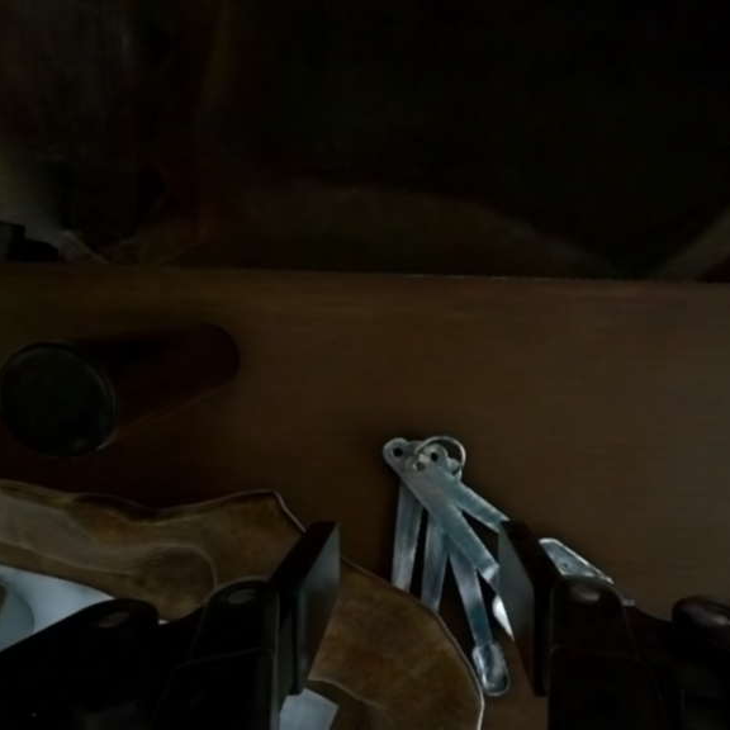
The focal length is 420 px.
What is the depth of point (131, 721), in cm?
6.4
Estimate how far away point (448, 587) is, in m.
0.21
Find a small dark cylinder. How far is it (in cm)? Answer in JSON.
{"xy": [57, 390], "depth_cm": 11.0}
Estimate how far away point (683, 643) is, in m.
0.07
